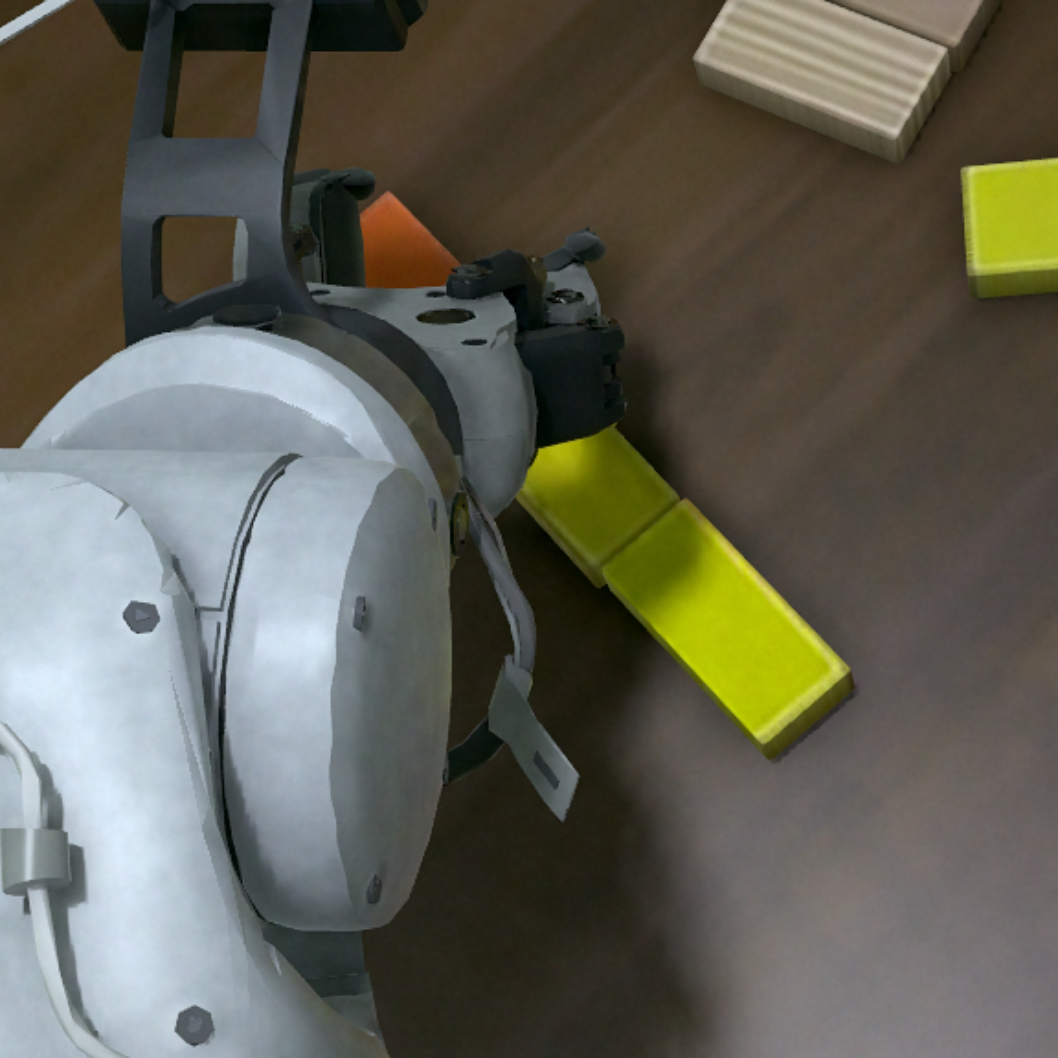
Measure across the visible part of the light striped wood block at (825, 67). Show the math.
Real span ~ 6.1 cm
Endpoints: (713, 22), (930, 109)
Span in the image = sqrt((930 - 713)**2 + (109 - 22)**2) = 234 px
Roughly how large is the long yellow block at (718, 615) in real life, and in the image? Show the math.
Real span ~ 6.3 cm
Endpoints: (642, 534), (816, 721)
Span in the image = sqrt((816 - 642)**2 + (721 - 534)**2) = 255 px
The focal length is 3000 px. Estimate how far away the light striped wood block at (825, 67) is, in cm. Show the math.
Depth = focal length * real span / span in the image = 3000 * 6.1 / 234 = 78.2 cm
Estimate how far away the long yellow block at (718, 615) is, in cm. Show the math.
Depth = focal length * real span / span in the image = 3000 * 6.3 / 255 = 74.1 cm
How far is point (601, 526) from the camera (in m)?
0.74
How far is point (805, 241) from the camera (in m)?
0.77
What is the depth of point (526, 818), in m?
0.74
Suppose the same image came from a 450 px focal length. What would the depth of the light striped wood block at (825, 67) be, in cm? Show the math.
Depth = focal length * real span / span in the image = 450 * 6.1 / 234 = 11.7 cm
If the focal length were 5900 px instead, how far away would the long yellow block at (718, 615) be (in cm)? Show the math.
Depth = focal length * real span / span in the image = 5900 * 6.3 / 255 = 145.8 cm
